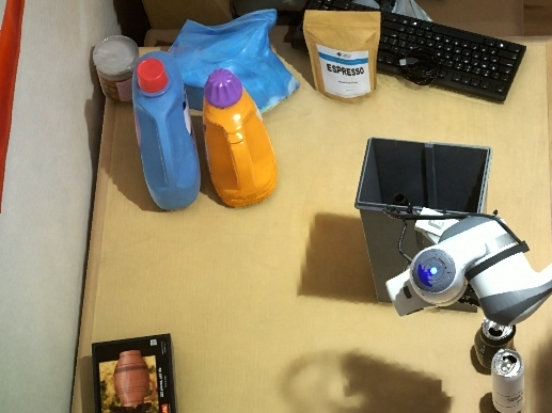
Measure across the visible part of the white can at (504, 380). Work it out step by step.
Actual size ≈ 5.6 cm
Edge pixels: (492, 380), (524, 380)
Apparent size = 524 - 492 = 32 px
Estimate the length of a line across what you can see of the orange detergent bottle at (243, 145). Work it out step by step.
Actual size ≈ 12.5 cm
Edge pixels: (206, 155), (270, 139)
Apparent size = √((270 - 206)² + (155 - 139)²) = 66 px
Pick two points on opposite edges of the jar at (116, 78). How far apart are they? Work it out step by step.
Actual size ≈ 13.5 cm
Edge pixels: (116, 35), (116, 102)
Apparent size = 102 - 35 = 67 px
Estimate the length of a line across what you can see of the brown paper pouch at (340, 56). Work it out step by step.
Actual size ≈ 13.3 cm
Edge pixels: (309, 56), (376, 58)
Apparent size = √((376 - 309)² + (58 - 56)²) = 67 px
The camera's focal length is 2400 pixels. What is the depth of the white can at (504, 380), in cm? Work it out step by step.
Depth = focal length × actual size / apparent size = 2400 × 5.6 / 32 = 420.0 cm
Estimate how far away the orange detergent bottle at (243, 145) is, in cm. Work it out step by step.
Depth = focal length × actual size / apparent size = 2400 × 12.5 / 66 = 454.5 cm
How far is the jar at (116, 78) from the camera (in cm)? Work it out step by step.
Depth = focal length × actual size / apparent size = 2400 × 13.5 / 67 = 483.6 cm
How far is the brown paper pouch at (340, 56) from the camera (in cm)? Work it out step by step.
Depth = focal length × actual size / apparent size = 2400 × 13.3 / 67 = 476.4 cm
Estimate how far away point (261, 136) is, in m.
4.50
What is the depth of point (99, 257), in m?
4.53
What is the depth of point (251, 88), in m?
4.62
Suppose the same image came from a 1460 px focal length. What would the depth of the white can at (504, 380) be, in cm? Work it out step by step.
Depth = focal length × actual size / apparent size = 1460 × 5.6 / 32 = 255.5 cm
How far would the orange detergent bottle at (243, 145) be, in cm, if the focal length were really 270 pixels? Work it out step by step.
Depth = focal length × actual size / apparent size = 270 × 12.5 / 66 = 51.1 cm
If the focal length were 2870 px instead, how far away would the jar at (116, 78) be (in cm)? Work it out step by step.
Depth = focal length × actual size / apparent size = 2870 × 13.5 / 67 = 578.3 cm
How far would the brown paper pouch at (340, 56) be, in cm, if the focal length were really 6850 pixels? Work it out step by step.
Depth = focal length × actual size / apparent size = 6850 × 13.3 / 67 = 1359.8 cm
